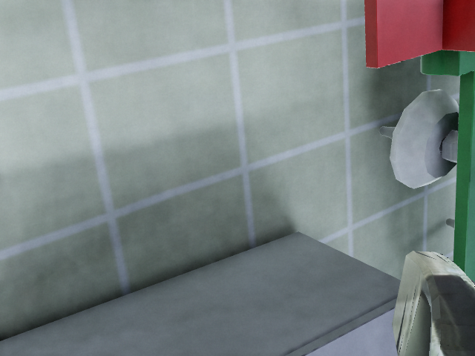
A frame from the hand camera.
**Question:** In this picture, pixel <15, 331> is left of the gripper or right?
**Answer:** left

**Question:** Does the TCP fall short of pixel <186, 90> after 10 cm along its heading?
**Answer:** No

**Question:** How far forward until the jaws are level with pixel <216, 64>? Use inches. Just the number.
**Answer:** 2.4

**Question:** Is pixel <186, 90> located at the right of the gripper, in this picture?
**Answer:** No

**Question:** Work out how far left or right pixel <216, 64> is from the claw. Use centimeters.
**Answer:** 4.7 left

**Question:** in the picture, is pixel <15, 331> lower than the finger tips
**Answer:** Yes

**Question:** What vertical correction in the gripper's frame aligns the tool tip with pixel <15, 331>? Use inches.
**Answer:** 1.0 down

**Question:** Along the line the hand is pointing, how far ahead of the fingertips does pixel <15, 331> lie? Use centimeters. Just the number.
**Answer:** 1.7

